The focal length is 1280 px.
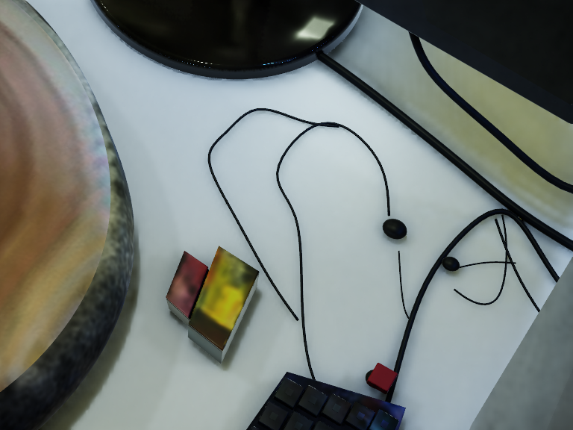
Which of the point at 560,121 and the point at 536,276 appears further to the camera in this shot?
the point at 560,121

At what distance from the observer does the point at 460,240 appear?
84.4 centimetres

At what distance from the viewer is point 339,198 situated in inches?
33.51

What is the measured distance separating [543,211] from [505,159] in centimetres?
4.6

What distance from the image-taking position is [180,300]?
784mm

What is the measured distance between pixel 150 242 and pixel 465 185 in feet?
0.710

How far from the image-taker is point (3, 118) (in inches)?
30.80

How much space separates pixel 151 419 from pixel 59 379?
7.3 centimetres

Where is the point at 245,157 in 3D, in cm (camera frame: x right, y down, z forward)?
(-2.8, -3.9, 86.0)

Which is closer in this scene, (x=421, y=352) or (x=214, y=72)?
(x=421, y=352)

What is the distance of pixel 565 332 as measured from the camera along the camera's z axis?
490 mm

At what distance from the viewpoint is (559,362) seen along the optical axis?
47.3 cm

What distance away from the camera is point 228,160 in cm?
85.8

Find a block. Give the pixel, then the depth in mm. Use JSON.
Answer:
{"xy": [224, 287], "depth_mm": 783}

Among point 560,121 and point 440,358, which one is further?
point 560,121

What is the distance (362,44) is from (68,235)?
278 mm

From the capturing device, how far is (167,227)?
2.723 feet

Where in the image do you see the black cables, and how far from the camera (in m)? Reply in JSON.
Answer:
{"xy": [486, 184], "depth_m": 0.859}

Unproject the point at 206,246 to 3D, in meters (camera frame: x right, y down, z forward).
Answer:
(-0.052, 0.020, 0.826)
